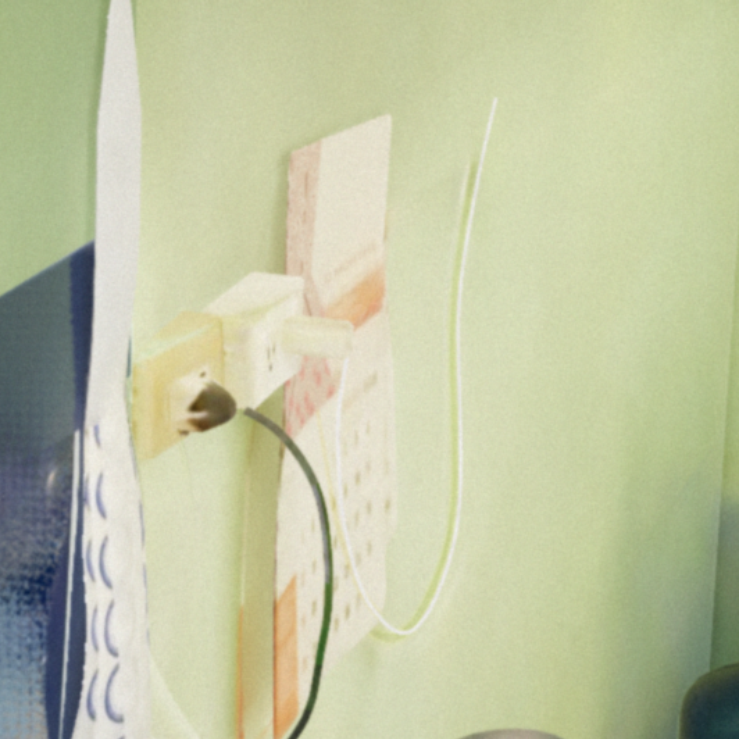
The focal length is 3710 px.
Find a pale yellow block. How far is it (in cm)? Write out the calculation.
Location: (174, 393)
Opposite edges: (168, 323), (187, 437)
Size in the image = √((187 − 168)² + (437 − 323)²) = 116 px
True size ≈ 8.0 cm
Depth = focal length × true size / size in the image = 3710 × 8.0 / 116 = 255.9 cm
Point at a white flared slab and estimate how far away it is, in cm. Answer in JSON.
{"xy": [118, 685], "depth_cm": 230.6}
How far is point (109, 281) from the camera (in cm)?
222.8
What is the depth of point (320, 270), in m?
2.878
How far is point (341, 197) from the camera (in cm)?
292.2
